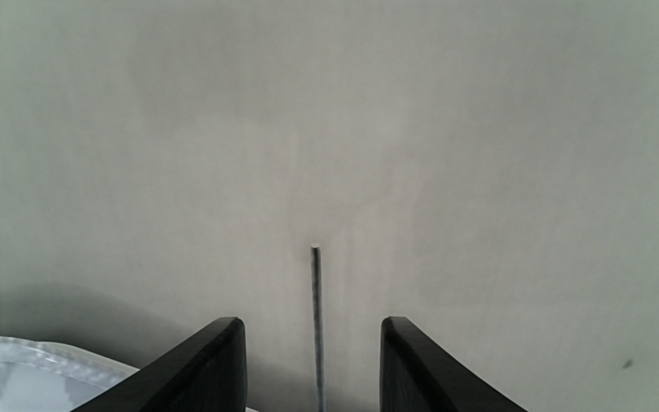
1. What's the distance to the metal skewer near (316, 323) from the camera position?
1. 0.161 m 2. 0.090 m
2. 0.090 m
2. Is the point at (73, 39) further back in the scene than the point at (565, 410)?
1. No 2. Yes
1. No
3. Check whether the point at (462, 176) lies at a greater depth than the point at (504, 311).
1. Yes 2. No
2. No
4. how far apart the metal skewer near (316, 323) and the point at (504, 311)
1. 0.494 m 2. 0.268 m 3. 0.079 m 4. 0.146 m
3. 0.079 m
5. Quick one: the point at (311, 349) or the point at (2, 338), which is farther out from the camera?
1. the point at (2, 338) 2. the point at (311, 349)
2. the point at (311, 349)
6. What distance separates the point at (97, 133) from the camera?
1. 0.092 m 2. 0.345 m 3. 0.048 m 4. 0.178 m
1. 0.092 m
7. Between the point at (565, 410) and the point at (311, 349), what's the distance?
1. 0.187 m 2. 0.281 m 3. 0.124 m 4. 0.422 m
3. 0.124 m
